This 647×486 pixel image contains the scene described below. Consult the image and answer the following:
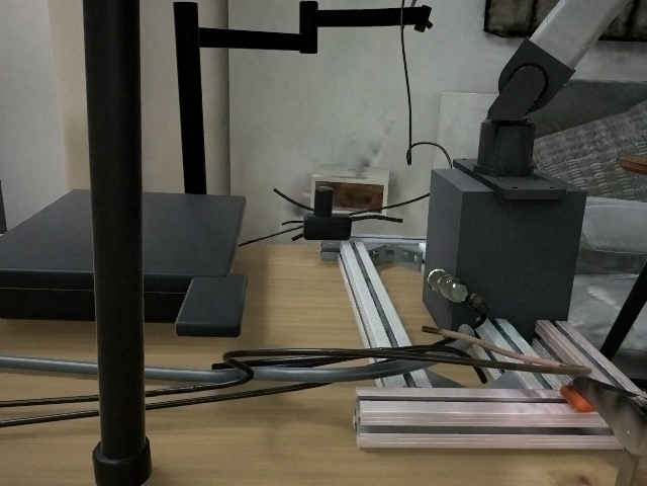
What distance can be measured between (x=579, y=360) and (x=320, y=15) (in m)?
0.790

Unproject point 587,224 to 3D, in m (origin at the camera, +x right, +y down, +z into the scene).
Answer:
(0.596, -0.042, 1.285)

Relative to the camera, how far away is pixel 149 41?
170.9cm

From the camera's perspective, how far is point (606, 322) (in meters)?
1.091

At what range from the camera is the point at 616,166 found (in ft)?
6.196

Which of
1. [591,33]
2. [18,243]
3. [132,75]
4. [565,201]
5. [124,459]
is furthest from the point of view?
[18,243]

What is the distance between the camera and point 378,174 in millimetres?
2409

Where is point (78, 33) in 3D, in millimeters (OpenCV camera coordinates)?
(-611, -520, 1419)

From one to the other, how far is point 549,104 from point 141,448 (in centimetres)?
216.0

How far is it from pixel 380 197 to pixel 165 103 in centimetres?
90.9

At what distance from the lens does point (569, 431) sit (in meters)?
0.507

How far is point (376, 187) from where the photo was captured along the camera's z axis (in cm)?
229.1

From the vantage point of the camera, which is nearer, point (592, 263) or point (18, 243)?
point (18, 243)

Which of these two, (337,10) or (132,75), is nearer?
(132,75)

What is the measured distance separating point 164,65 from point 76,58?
424mm

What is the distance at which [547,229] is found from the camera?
0.638 meters

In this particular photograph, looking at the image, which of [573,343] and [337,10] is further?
[337,10]

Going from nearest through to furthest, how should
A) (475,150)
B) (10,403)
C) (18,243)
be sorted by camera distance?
(10,403) < (18,243) < (475,150)

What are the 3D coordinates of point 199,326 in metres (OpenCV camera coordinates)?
(-0.112, 0.075, 0.514)

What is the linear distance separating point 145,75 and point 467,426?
4.978 ft

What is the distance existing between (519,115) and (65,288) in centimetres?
52.4

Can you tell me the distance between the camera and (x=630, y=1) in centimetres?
226.8

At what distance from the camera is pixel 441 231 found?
2.316 ft
